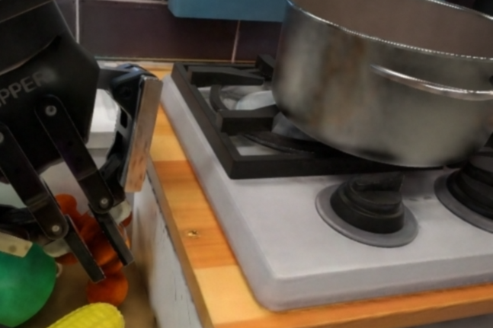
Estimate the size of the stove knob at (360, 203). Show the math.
Actual span: about 3.3 cm
Edge pixels: (330, 204), (403, 202)
Apparent span = sqrt((403 - 330)^2 + (204 - 202)^2) = 73 px
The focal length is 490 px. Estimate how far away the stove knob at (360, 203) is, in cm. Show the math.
Depth = focal length * actual span / apparent span = 490 * 3.3 / 73 = 22.2 cm
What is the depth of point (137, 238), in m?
0.341
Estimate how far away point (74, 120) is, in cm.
22.6
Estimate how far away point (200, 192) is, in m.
0.264
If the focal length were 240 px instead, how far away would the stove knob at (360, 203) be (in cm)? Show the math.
Depth = focal length * actual span / apparent span = 240 * 3.3 / 73 = 10.8 cm
